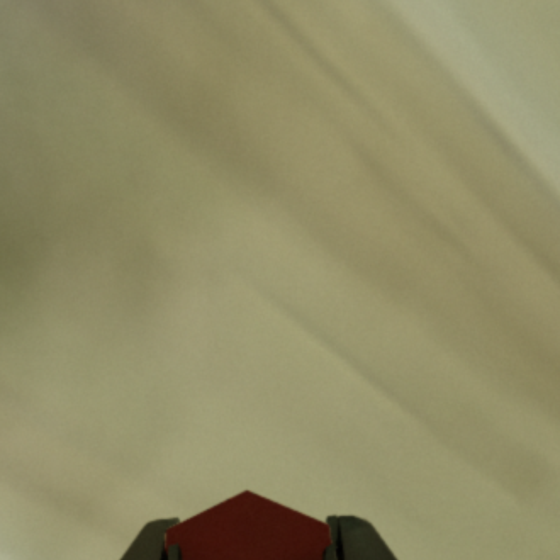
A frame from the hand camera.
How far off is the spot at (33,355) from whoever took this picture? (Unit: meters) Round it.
About 0.20 m.
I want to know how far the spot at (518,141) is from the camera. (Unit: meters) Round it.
About 0.21 m.
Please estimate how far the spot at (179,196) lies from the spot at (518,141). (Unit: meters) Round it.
About 0.07 m.
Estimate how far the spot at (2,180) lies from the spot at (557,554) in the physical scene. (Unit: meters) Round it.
About 0.19 m.
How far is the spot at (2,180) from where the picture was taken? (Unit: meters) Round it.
About 0.18 m.
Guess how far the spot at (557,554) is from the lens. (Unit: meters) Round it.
About 0.28 m.
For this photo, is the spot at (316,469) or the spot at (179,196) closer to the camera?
The spot at (179,196).
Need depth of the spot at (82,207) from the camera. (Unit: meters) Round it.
About 0.19 m.
